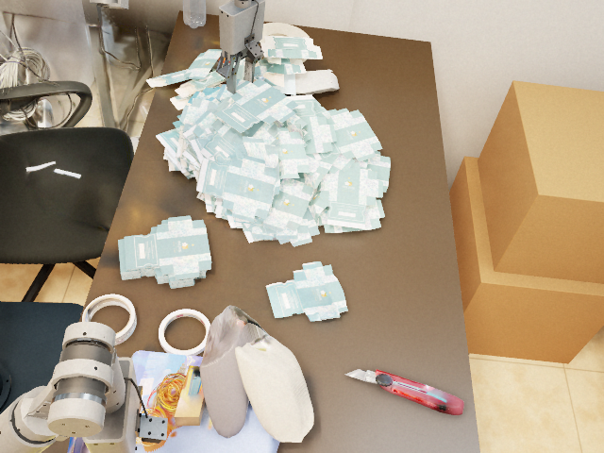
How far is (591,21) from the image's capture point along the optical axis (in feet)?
5.836

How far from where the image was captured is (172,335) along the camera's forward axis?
118.0 centimetres

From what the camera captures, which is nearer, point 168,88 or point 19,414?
point 19,414

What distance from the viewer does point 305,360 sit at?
1175 millimetres

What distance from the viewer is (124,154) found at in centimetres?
190.6

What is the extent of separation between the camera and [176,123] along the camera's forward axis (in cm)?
148.6

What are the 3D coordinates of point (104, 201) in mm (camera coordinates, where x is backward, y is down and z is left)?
(-1784, -69, 547)

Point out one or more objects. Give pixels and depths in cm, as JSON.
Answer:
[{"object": "white cable coil", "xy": [30, 107], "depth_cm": 192.3}, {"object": "teal flat box", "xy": [248, 105], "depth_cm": 141.6}]

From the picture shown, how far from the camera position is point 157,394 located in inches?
40.50

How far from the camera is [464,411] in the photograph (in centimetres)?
114.5

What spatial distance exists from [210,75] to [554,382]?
4.701ft

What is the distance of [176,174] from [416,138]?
23.22 inches

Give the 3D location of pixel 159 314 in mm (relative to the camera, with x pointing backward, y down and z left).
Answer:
(-1205, 165, 265)

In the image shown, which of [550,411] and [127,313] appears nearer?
[127,313]

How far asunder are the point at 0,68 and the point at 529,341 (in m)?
1.790

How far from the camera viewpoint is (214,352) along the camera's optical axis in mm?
1012

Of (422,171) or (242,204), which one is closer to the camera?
(242,204)

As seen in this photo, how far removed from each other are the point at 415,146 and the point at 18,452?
1.160 metres
